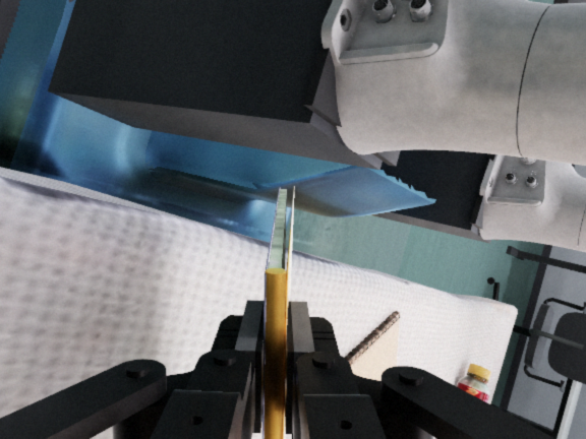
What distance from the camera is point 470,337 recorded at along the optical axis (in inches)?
37.55

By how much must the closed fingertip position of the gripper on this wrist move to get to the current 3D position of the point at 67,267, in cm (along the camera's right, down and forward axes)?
(-11.2, -1.1, 10.6)

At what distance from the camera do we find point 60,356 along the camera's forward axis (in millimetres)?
264

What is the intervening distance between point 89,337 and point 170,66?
1.074 feet

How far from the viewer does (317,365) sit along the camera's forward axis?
0.361ft

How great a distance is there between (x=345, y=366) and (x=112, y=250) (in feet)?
0.66

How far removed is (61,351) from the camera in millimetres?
264

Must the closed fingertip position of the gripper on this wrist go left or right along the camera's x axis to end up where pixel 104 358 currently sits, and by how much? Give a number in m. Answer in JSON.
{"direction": "left", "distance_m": 0.105}

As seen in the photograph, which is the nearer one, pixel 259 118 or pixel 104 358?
pixel 104 358

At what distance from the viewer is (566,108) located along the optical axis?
0.33 meters

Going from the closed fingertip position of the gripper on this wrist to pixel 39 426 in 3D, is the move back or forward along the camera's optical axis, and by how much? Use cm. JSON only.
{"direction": "back", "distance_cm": 6.4}

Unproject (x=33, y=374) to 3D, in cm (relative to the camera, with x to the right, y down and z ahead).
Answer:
(-13.4, 8.0, 25.4)

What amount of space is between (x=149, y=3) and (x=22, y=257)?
414mm

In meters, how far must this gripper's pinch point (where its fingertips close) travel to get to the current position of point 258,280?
0.24

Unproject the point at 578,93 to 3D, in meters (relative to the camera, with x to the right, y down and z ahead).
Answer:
(0.178, -0.079, 0.319)

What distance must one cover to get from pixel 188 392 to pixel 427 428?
0.05 metres

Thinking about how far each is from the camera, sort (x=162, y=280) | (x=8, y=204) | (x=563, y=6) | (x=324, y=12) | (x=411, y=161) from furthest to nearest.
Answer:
(x=411, y=161)
(x=324, y=12)
(x=563, y=6)
(x=162, y=280)
(x=8, y=204)

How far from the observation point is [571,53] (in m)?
0.32

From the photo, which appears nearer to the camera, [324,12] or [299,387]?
[299,387]

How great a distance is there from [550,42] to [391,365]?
428 mm

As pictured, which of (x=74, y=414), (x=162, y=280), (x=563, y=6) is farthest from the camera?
(x=563, y=6)

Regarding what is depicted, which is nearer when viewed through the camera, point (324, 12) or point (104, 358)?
point (104, 358)

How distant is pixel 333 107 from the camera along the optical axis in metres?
0.41

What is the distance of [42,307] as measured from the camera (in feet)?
0.82

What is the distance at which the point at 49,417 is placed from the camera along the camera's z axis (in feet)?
0.29

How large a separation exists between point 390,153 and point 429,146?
0.299 feet

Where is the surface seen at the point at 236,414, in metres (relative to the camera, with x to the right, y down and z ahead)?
(-0.010, 0.034, 0.087)
